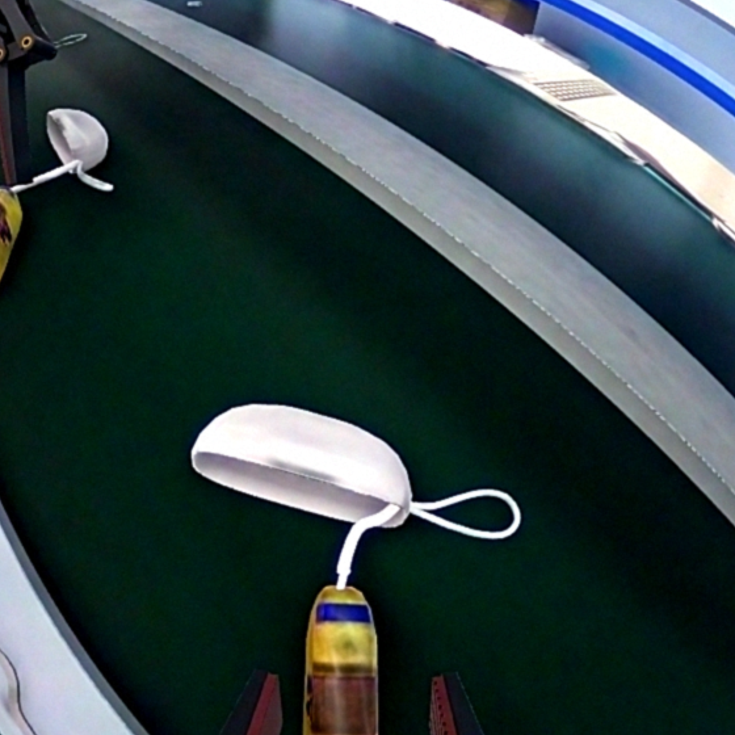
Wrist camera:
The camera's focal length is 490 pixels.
Q: fingers -> the white casing near <76, 148>: lateral, vertical, depth in millimetres? Use a full sentence.
A: For the jaws to reach the white casing near <76, 148>, they need to travel 211 mm left, 268 mm up and 150 mm forward.
Q: fingers -> the point at <242, 453>: lateral, vertical, depth in millimetres? Use a full sentence.
A: For the jaws to reach the point at <242, 453>, they need to travel 46 mm left, 73 mm up and 55 mm forward.
Q: fingers -> the point at <302, 415>: lateral, vertical, depth in millimetres? Use a full sentence.
A: For the jaws to reach the point at <302, 415>, they need to travel 25 mm left, 87 mm up and 79 mm forward.
